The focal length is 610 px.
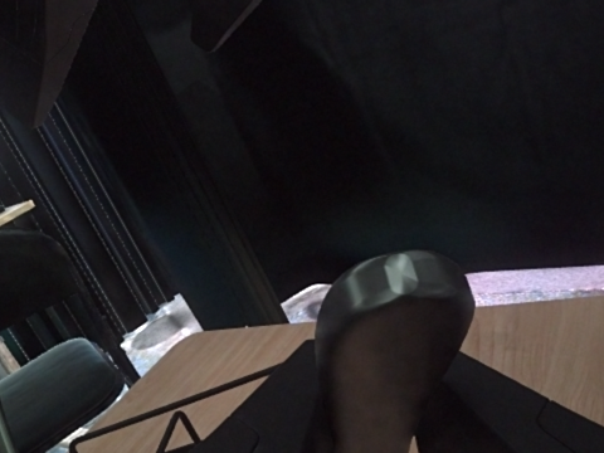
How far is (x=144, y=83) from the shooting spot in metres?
1.440

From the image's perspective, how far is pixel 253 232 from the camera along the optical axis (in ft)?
5.568

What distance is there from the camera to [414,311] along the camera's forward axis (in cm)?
6.0

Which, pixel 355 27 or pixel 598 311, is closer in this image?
pixel 598 311

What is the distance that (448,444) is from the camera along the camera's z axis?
82 millimetres

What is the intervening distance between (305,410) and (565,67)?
120.9 cm

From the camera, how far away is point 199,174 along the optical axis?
1.536 metres

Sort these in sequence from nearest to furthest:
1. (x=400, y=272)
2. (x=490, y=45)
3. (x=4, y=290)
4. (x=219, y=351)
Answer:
(x=400, y=272)
(x=219, y=351)
(x=4, y=290)
(x=490, y=45)

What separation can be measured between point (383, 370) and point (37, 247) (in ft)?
3.499

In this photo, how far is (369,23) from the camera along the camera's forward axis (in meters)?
1.271

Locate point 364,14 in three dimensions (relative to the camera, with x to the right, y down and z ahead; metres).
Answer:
(0.131, -0.444, 1.266)

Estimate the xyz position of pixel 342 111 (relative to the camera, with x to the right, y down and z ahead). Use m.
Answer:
(0.100, -0.280, 1.472)

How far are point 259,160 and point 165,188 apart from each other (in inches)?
10.55

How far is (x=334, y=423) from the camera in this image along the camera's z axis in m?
0.085

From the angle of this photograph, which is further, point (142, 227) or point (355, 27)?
point (142, 227)

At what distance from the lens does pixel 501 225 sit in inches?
53.41

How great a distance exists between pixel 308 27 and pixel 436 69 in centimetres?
33.5
